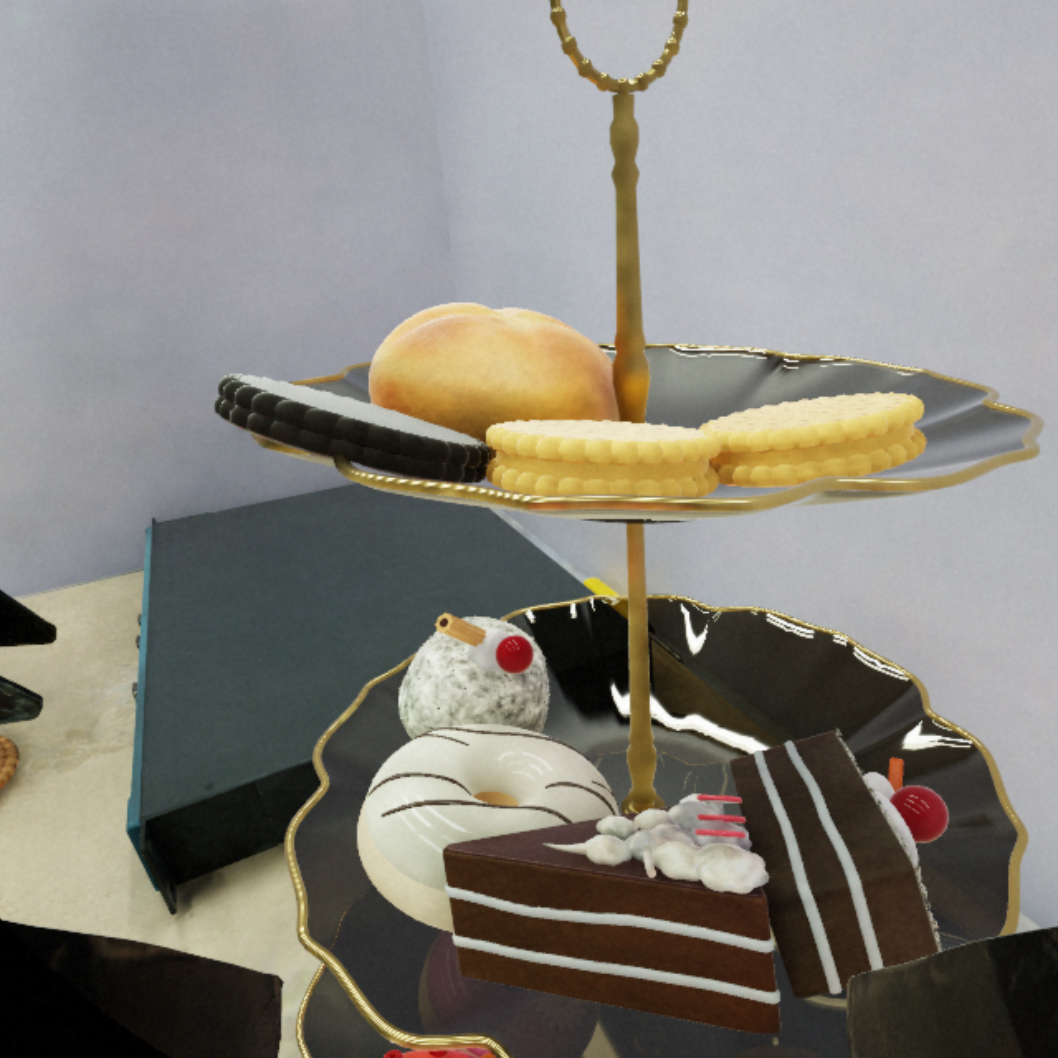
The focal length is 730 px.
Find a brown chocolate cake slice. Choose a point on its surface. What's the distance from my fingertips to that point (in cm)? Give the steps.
Where the fingertips would meet: at (572, 966), depth: about 9.8 cm
Brown chocolate cake slice: at (657, 898), depth: about 15.3 cm
Forward = object depth - fingertip depth = 15.3 - 9.8 = 5.5 cm
Right of the fingertips: about 1.6 cm
Down from the fingertips: about 1.9 cm
Straight-line distance = sqrt(forward^2 + right^2 + down^2) = sqrt(5.5^2 + 1.6^2 + 1.9^2) = 6.0 cm
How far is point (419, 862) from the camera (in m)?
0.174
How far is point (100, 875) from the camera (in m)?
0.370
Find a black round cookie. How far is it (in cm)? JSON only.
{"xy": [427, 443], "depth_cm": 12.6}
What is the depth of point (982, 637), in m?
0.326
